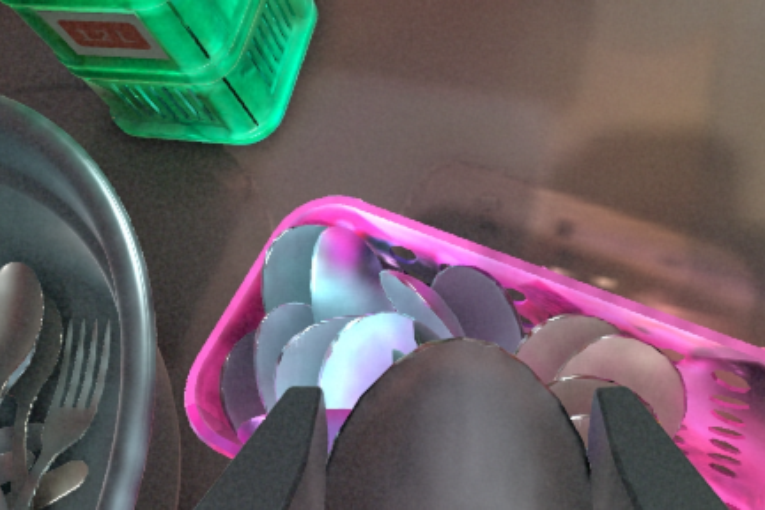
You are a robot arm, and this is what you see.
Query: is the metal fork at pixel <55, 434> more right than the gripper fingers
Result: no
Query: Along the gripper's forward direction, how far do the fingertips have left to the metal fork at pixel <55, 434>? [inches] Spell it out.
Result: eight inches
